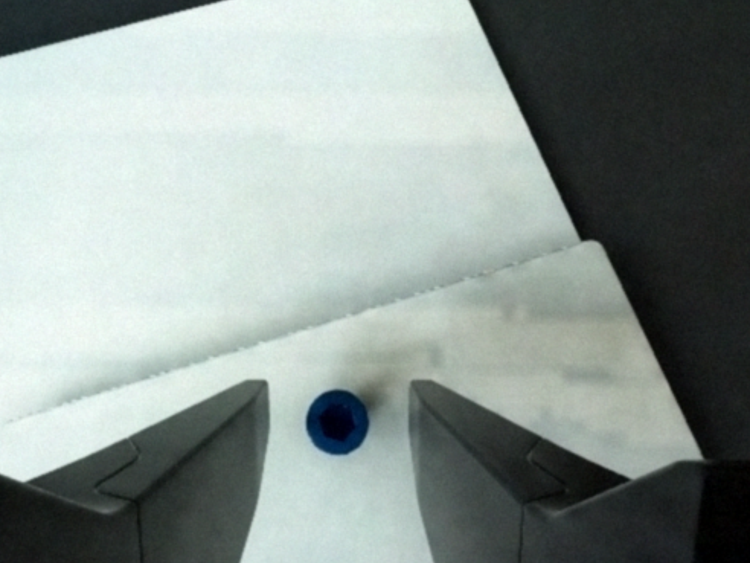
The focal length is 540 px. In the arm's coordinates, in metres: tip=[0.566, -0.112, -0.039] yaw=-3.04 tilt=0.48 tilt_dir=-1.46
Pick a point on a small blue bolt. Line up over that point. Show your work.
Small blue bolt: at (346, 414)
Spot straight below the gripper: (340, 409)
Error right in the image ≈ 0.001 m
Error up in the image ≈ -0.001 m
Image right, in the arm's axes = (cos(yaw), sin(yaw)) = (cos(-3.04), sin(-3.04)) = (-0.995, -0.101)
Image up, in the arm's axes = (-sin(yaw), cos(yaw)) = (0.101, -0.995)
Move = error right × image right + error up × image up = 0.001 × (-0.995, -0.101) + (-0.001) × (0.101, -0.995) = (-0.001, 0.001) m
Target = tip + move = (0.566, -0.112) + (-0.001, 0.001) = (0.565, -0.111) m
Distance to move = √((-0.001)² + 0.001²) = 0.001 m
Lined up before the move (within 0.02 m)? 0.001 < 0.02, so yes
